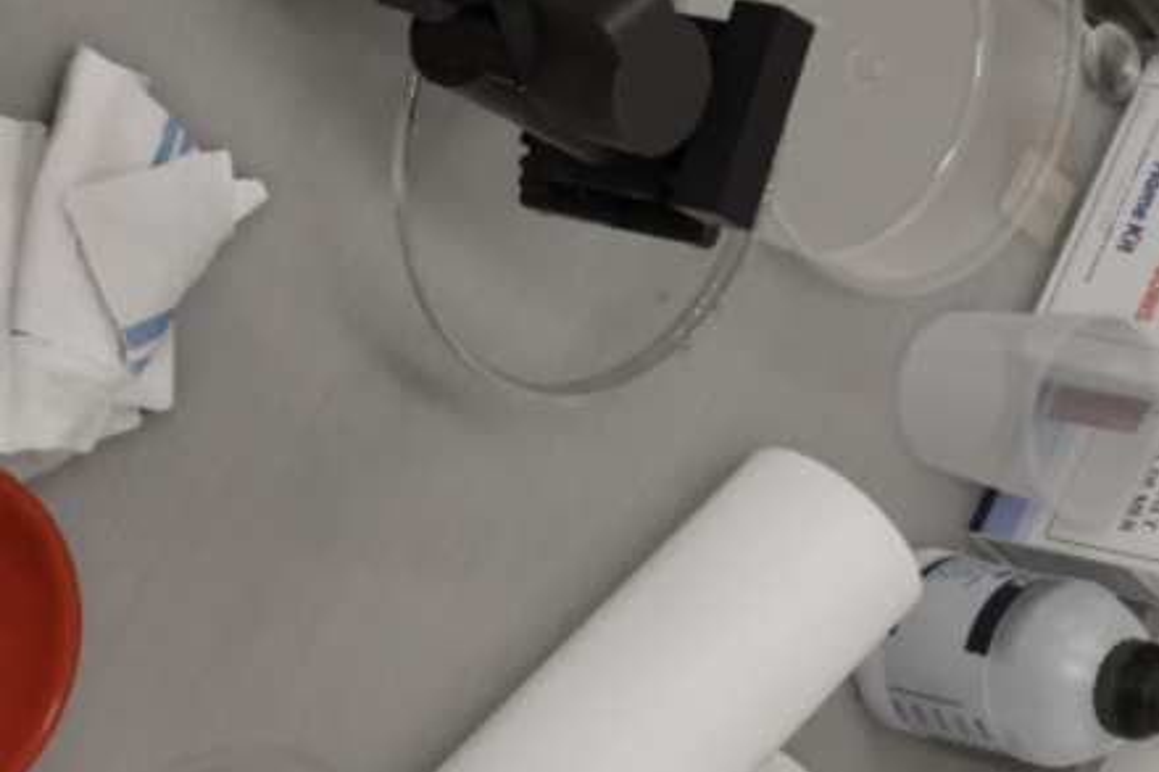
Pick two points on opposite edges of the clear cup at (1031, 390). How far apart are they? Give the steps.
Actual span ≈ 10.1 cm
Edge pixels: (1031, 313), (1031, 500)
Span in the image = 500 − 313 = 187 px
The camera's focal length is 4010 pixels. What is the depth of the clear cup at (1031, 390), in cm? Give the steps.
Depth = focal length × actual span / span in the image = 4010 × 10.1 / 187 = 216.6 cm
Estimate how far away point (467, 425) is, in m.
1.957
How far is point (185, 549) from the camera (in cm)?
184.0
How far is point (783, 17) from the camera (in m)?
1.637
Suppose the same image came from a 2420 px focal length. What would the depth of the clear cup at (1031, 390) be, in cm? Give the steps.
Depth = focal length × actual span / span in the image = 2420 × 10.1 / 187 = 130.7 cm
